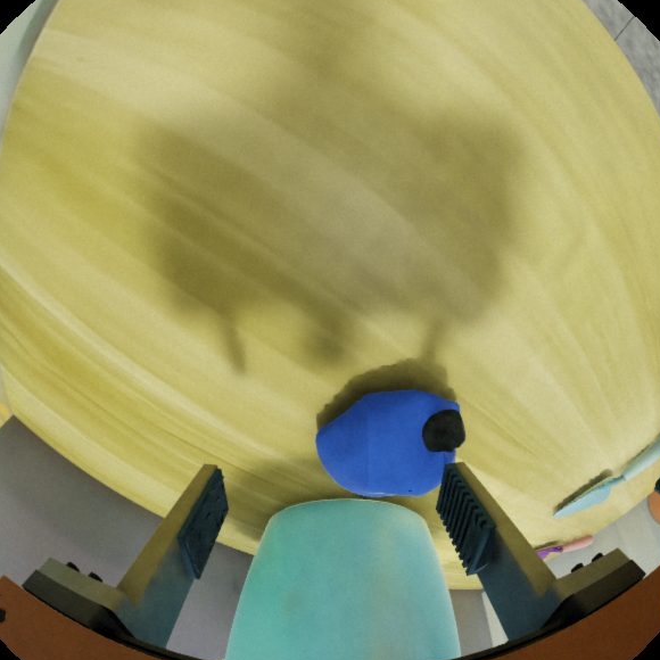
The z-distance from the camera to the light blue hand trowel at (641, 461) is 21 centimeters.
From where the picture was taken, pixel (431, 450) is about 13 centimeters away.
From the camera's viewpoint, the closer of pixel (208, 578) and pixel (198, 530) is pixel (198, 530).
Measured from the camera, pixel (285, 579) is 16 centimeters away.
